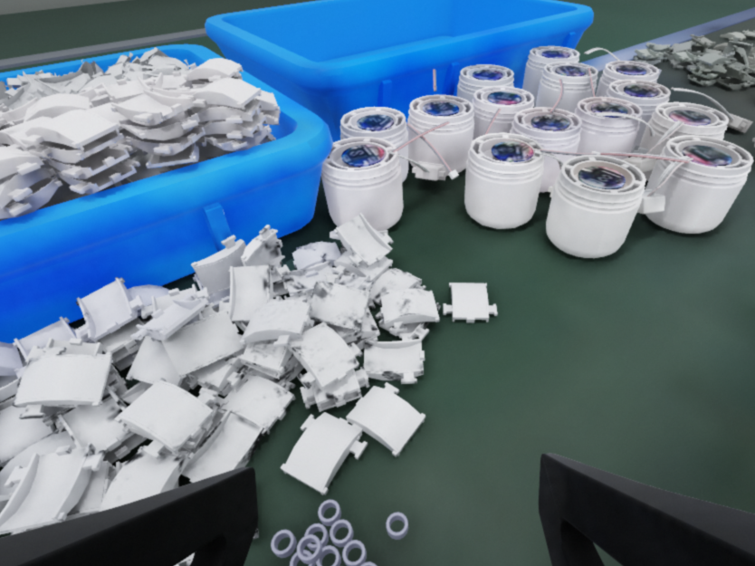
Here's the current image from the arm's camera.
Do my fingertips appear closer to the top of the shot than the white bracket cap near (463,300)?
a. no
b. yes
a
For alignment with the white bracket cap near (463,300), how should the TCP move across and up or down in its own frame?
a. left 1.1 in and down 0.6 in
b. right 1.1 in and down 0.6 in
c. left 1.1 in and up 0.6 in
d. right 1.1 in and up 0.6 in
d
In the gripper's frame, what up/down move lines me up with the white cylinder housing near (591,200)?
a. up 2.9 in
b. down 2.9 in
a
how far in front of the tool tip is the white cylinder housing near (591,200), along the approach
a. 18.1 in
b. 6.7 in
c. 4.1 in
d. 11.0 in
b
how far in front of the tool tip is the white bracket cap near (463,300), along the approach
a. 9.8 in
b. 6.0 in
b
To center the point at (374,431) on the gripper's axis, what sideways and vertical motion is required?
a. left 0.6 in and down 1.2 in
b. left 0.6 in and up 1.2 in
a
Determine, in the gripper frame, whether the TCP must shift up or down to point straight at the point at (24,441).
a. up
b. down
b
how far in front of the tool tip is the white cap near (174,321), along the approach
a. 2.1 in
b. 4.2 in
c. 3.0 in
b
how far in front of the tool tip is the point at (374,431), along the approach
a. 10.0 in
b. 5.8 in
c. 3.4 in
c
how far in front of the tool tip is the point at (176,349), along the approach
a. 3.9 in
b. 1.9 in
a
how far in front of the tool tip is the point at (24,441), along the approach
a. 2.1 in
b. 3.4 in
b
